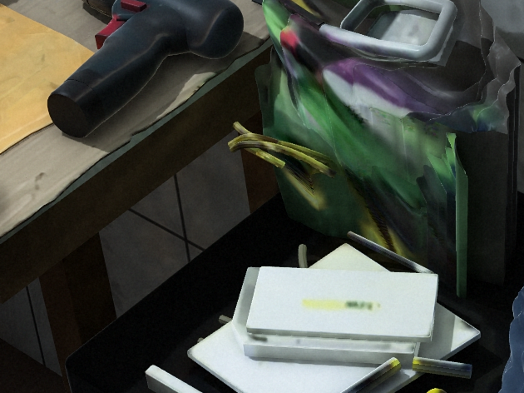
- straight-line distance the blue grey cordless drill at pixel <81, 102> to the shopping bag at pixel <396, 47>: 0.27 m
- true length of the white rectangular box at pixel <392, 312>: 0.15 m
